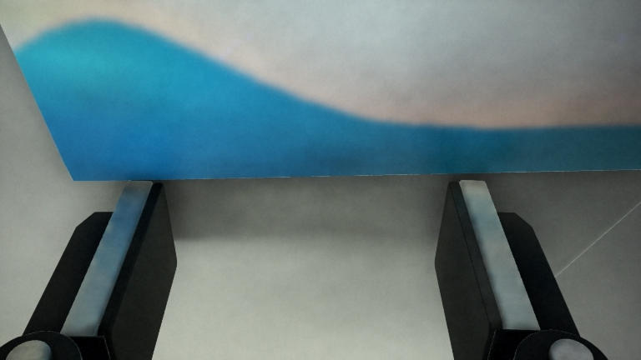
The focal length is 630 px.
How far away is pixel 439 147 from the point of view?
0.338ft

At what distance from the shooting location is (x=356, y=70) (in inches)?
3.35

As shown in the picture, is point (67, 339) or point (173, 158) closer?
point (67, 339)

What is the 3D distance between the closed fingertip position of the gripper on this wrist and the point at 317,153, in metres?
0.023

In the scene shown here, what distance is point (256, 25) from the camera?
80 millimetres

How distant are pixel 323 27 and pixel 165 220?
54 mm

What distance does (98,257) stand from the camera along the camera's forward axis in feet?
0.319

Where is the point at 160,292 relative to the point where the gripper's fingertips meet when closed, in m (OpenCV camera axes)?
(-0.026, 0.014, -0.012)

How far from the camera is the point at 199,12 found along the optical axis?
78 millimetres

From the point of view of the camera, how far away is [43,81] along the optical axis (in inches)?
3.64

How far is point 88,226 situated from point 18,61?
31 mm

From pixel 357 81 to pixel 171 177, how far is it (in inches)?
1.63

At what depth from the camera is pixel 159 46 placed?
8.3 centimetres

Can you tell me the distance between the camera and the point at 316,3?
0.076 m

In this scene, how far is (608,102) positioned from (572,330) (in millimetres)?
34

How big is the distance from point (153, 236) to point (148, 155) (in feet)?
0.047

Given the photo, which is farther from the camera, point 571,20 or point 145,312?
point 145,312

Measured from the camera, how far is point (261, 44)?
82mm

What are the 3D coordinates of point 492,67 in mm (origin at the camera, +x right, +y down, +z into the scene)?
(23, -15, 85)

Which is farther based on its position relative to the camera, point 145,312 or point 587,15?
point 145,312

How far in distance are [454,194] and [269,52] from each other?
4.6cm

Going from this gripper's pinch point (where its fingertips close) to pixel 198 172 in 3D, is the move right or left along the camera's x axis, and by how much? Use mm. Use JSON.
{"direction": "left", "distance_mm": 19}

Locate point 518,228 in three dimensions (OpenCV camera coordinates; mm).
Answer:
(34, 8, 109)

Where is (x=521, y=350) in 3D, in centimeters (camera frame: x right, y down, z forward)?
(2.6, 2.2, 8.0)
